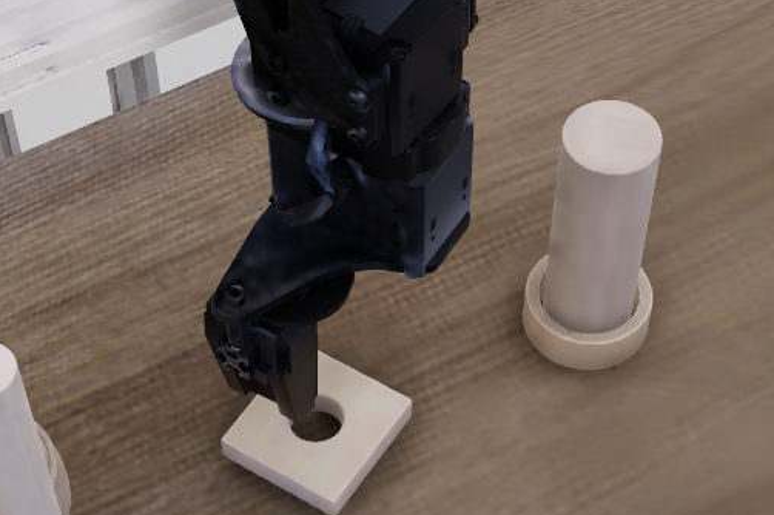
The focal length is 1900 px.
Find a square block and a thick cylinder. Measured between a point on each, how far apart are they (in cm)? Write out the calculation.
Square block: pixel (358, 403), depth ≈ 59.8 cm
Thick cylinder: pixel (609, 225), depth ≈ 56.3 cm
Gap in the image plane ≈ 9.1 cm
Depth gap = 59.8 - 56.3 = 3.5 cm
Distance = √(gap in the image plane² + depth gap²) = √(9.1² + 3.5²) = 9.7 cm
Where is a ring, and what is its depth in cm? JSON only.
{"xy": [548, 336], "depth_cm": 60.8}
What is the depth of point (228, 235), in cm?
65.1
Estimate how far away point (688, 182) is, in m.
0.66
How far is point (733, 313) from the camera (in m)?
0.63
